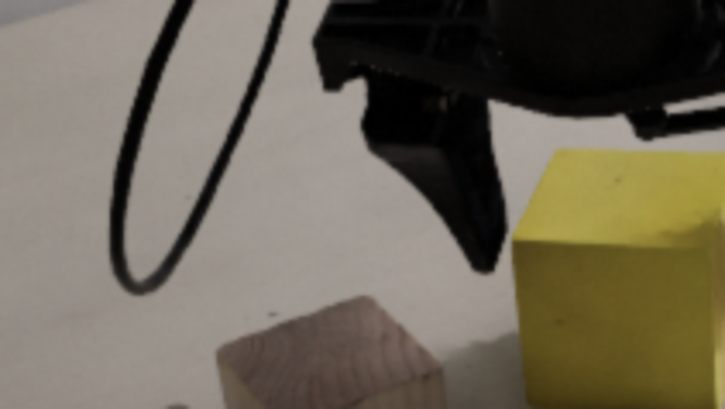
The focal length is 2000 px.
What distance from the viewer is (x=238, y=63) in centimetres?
87.3

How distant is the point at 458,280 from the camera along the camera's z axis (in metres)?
0.689

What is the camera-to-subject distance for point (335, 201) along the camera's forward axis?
2.463 feet

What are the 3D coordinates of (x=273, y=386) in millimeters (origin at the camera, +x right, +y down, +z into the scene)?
(-25, 50, 552)

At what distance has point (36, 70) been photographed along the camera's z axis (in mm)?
894

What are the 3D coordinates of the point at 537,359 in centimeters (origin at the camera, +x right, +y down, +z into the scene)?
(5.3, 4.7, 60.5)

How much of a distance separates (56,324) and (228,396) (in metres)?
0.139

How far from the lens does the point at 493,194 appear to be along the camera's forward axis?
24.22 inches

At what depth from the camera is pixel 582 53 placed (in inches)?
20.74

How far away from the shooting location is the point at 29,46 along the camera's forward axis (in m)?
0.920

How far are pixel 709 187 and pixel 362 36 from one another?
4.54 inches

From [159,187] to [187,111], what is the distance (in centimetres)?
6.6

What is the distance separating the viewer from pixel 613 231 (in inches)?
22.98

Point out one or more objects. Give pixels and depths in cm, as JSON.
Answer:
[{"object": "yellow cube", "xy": [640, 249], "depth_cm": 57.5}]
